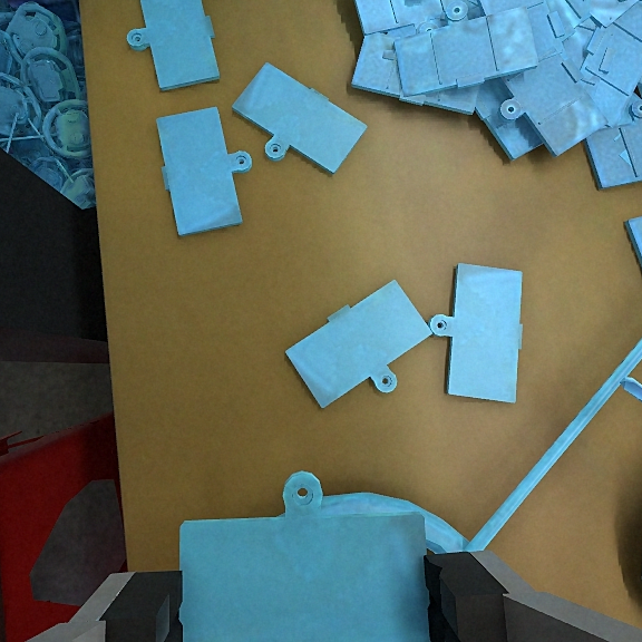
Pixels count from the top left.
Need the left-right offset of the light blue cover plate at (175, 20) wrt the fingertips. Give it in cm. left by 5.4 cm
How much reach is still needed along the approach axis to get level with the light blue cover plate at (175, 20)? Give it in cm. approx. 5.4 cm
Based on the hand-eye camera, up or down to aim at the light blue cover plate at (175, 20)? up
